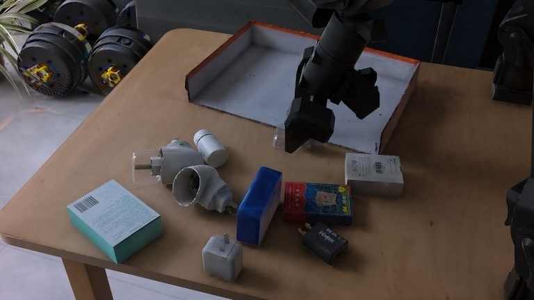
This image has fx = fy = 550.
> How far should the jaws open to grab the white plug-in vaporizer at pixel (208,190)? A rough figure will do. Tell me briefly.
7 cm
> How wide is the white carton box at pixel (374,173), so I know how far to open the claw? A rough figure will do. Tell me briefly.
Probably around 8 cm.
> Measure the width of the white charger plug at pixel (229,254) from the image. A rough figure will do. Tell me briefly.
Maybe 5 cm.
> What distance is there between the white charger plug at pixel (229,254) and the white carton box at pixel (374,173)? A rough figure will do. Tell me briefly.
Just about 25 cm.
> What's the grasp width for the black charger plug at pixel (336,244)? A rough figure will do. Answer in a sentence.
That'd be about 5 cm.
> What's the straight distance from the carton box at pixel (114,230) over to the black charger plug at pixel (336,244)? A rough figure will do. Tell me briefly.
Somewhere around 27 cm.
